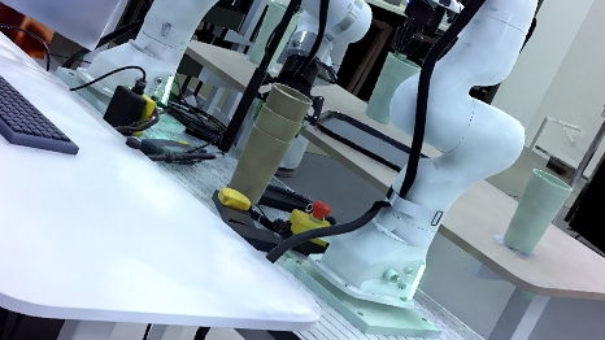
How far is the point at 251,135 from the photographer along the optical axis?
2.472m

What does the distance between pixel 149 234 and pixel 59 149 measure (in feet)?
0.891

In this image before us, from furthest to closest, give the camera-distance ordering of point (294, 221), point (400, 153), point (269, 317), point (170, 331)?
point (170, 331)
point (400, 153)
point (294, 221)
point (269, 317)

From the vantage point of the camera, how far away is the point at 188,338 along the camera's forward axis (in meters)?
3.736

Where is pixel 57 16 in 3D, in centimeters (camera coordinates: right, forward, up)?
(-47.7, 241.9, 30.0)

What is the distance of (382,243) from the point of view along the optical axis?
2.212 meters

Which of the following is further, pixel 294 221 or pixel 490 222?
pixel 490 222

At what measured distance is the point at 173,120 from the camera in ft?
9.280

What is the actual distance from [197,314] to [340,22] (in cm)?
100.7

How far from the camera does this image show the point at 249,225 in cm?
233.6

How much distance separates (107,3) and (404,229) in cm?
73.3

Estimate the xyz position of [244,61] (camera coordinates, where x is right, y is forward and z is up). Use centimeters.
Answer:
(-14.7, 316.1, 27.6)

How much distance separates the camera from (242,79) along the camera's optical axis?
9.593 ft

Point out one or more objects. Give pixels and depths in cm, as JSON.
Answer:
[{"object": "black tray", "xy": [396, 152], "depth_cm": 292.2}, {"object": "green cup", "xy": [545, 186], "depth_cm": 248.5}, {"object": "beige cup", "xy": [295, 112], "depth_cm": 243.9}, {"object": "keyboard", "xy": [18, 127], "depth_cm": 202.9}]

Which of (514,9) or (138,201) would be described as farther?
(514,9)

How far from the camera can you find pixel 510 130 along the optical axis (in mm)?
2209

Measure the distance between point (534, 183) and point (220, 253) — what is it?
2.653 ft

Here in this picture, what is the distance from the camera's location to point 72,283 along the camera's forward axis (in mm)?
1605
